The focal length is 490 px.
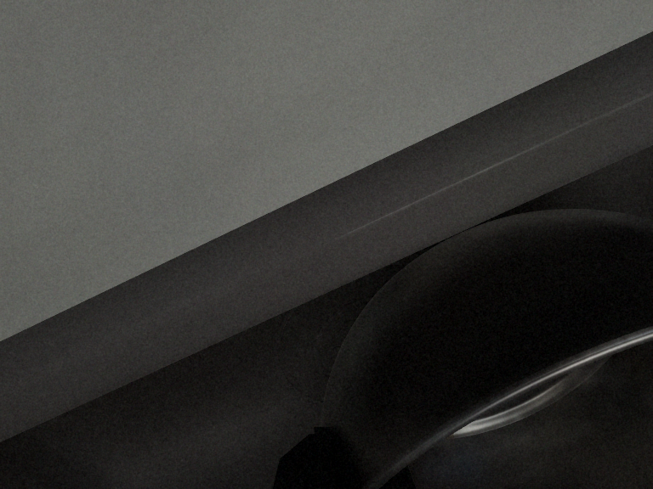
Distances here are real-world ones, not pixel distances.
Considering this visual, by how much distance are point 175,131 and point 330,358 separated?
0.391 feet

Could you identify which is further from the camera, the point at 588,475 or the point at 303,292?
the point at 588,475

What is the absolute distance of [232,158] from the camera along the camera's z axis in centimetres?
5.9

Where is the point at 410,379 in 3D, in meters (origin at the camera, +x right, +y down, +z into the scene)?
(0.015, 0.024, 0.085)

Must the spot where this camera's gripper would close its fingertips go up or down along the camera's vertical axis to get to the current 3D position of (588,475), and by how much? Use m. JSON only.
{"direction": "down", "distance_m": 0.023}

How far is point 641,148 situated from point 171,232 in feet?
0.199

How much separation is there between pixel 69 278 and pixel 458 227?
51mm

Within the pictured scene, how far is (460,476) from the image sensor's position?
0.157 meters

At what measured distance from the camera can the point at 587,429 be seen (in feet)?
0.509

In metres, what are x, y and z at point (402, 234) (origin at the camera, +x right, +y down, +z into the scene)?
(0.010, -0.001, 0.061)

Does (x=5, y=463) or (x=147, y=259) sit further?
(x=5, y=463)

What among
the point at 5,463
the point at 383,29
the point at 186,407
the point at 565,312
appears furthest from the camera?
the point at 186,407

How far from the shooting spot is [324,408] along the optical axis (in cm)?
11.0

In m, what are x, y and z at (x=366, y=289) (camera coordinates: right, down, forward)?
(0.012, 0.014, 0.147)

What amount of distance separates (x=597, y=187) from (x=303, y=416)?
0.123m

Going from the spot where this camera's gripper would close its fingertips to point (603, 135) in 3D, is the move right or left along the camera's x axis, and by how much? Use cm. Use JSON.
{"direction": "right", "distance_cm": 3.0}

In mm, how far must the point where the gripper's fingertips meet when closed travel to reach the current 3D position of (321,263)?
67

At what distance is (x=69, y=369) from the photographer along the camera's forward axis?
63 millimetres

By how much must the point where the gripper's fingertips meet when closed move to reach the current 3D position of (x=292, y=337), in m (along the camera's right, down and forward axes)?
(-0.014, -0.019, 0.043)

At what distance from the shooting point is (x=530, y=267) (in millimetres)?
86

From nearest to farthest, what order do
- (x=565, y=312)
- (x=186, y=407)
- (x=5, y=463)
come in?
(x=565, y=312) < (x=5, y=463) < (x=186, y=407)

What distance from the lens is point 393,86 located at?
5.7cm

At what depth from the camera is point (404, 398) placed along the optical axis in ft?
0.276

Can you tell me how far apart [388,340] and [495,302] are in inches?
0.85

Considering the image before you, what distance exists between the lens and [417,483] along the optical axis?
0.495ft

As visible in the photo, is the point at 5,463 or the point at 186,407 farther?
the point at 186,407

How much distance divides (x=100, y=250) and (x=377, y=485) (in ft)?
0.176
